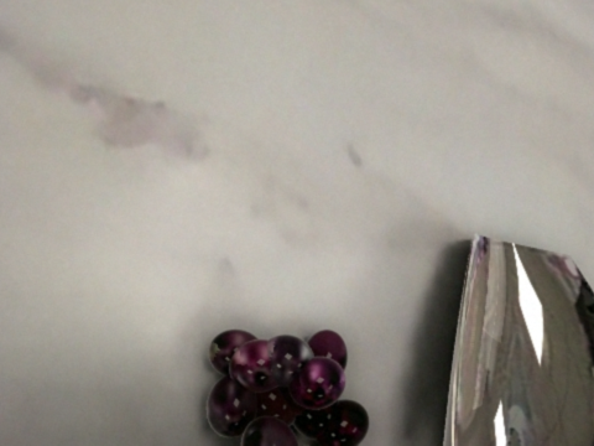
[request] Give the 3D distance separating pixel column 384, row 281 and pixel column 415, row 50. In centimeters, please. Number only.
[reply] 13.5
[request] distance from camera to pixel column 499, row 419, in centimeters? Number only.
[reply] 18.8
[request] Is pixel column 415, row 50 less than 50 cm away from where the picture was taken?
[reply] Yes
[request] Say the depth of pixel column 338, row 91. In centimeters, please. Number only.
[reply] 21.0
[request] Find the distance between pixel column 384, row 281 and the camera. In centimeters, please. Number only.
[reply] 19.3
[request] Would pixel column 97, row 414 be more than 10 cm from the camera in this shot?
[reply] Yes
